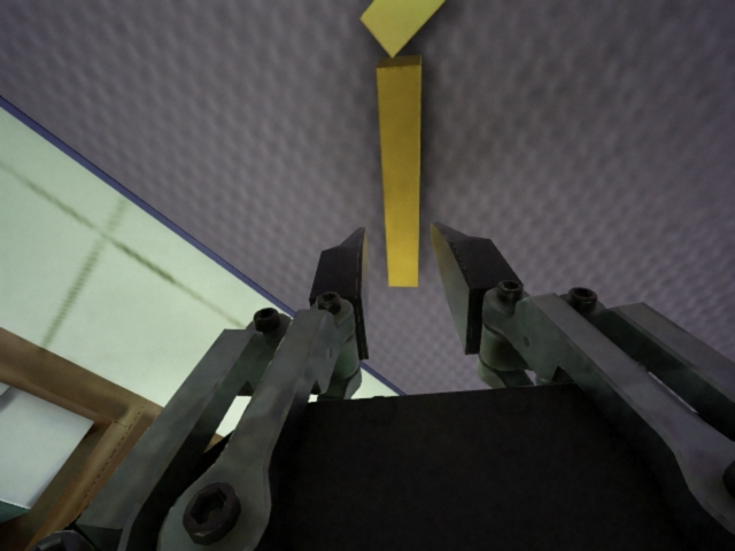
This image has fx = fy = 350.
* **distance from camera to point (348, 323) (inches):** 3
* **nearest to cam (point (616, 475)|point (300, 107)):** point (616, 475)
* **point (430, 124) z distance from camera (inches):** 6
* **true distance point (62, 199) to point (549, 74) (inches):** 10
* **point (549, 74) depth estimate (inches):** 5
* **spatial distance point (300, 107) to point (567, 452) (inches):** 6
